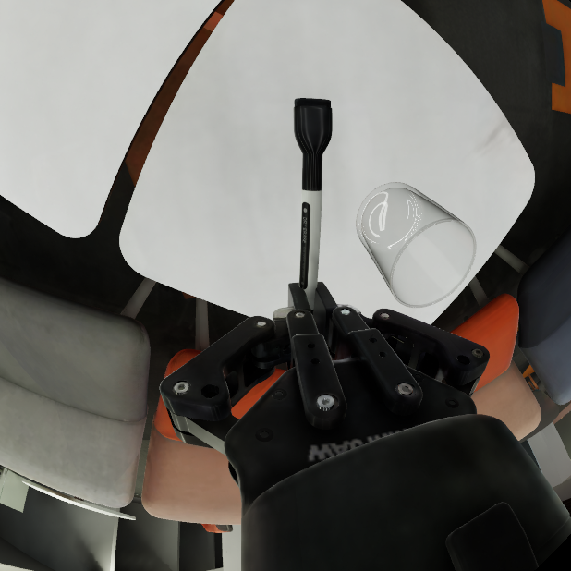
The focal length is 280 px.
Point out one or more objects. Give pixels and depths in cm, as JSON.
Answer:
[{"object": "glass cup", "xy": [424, 236], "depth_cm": 25.6}]

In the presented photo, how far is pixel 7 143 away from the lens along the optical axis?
149 mm

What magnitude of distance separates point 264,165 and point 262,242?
0.245ft

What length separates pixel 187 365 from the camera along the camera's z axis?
9.2cm

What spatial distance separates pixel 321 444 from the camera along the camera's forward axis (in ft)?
0.219

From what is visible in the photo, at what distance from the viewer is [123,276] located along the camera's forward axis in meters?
0.987

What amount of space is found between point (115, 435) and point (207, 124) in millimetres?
1100

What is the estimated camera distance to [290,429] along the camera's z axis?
72 mm

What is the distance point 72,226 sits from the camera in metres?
0.220

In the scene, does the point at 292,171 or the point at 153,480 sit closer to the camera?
the point at 292,171

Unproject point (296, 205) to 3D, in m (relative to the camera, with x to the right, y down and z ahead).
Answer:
(0.010, -0.072, 0.244)

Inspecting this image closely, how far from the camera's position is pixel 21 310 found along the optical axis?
0.495 meters

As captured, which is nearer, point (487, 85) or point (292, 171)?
point (292, 171)

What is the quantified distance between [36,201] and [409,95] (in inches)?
14.73

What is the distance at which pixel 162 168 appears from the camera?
205mm

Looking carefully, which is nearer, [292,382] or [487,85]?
[292,382]

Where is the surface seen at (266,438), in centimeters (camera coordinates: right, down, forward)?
(-0.5, 4.2, 6.9)

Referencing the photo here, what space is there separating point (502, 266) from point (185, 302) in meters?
1.638
